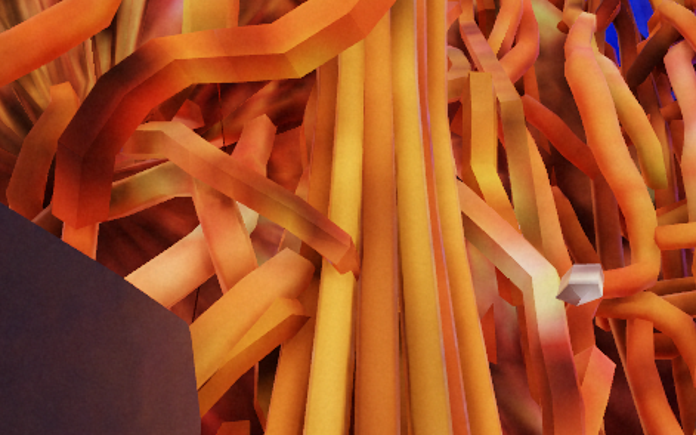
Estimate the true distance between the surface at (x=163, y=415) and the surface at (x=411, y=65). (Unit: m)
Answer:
0.075
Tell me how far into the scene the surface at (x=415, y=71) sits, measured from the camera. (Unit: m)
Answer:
0.132
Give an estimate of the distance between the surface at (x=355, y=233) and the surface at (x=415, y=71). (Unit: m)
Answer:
0.032
